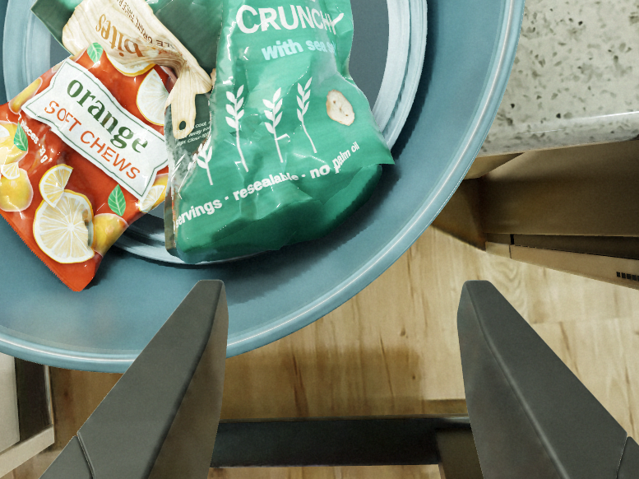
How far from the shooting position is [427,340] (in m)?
1.21

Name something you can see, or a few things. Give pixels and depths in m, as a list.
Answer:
- red snack bag (83, 185): 0.295 m
- green snack bag (270, 145): 0.243 m

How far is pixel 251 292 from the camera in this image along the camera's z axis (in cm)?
27.8

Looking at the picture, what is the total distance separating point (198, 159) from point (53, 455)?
4.101 feet

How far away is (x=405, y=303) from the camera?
1209 mm

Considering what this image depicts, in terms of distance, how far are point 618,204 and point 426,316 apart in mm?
767

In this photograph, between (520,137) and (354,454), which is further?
(354,454)

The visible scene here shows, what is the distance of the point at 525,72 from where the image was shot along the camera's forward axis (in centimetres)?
33.7

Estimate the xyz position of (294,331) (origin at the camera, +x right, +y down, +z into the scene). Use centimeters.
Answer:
(-0.9, 3.2, 22.5)

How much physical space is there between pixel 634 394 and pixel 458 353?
32.2 centimetres

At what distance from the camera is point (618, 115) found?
1.093ft

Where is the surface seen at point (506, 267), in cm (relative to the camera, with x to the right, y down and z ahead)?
(35.0, 5.1, 118.6)

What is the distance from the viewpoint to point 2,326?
0.803 feet

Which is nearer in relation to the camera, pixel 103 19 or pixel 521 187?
pixel 103 19

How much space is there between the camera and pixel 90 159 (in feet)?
0.96

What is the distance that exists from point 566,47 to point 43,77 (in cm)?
26.8

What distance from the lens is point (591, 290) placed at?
46.08 inches

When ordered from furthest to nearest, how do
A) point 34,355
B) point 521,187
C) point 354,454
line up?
point 354,454 → point 521,187 → point 34,355
